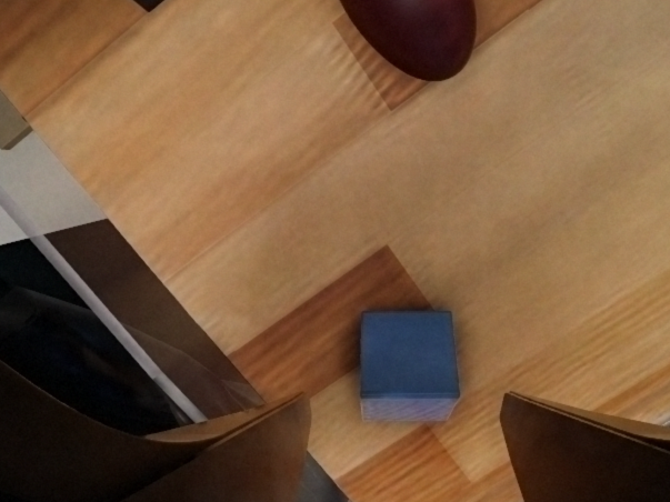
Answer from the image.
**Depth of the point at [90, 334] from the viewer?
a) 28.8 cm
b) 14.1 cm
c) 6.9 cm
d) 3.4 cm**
a

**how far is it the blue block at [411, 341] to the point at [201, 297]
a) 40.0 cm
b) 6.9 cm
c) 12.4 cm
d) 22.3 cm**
b

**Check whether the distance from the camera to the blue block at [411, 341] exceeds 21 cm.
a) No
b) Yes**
a

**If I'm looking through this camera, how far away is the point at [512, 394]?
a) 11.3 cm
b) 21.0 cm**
a

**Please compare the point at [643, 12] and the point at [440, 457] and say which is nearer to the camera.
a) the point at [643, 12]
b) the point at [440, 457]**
a

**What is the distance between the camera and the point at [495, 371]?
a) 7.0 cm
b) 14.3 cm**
b

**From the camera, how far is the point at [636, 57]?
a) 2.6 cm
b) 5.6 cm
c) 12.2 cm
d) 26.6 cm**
c

